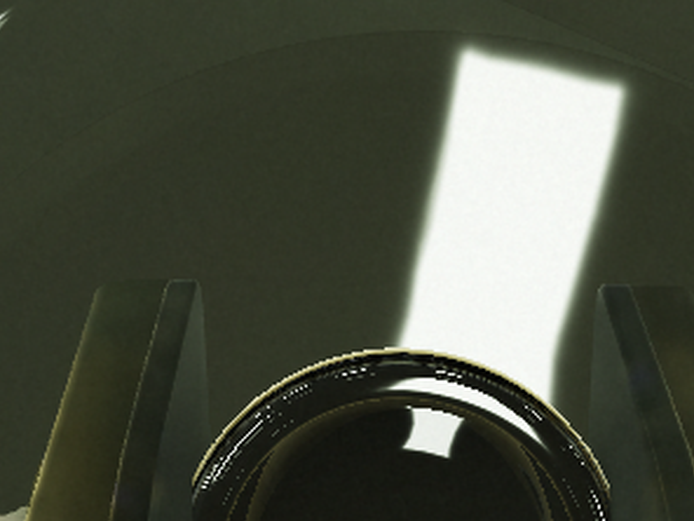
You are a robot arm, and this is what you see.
The z-distance from the camera to pixel column 683, row 423 is 0.10 m.
Between pixel column 207, row 388 and pixel column 648, row 425, the one that lies farther from the camera is pixel column 207, row 388.
Pixel column 101, row 512 has a depth from the camera of 0.09 m.
Pixel column 615, row 325 is at a depth of 0.12 m.
The distance separating pixel column 207, row 388 and pixel column 648, row 425 is roughly 0.04 m.
The distance from the camera to pixel column 92, row 461 is 0.10 m.
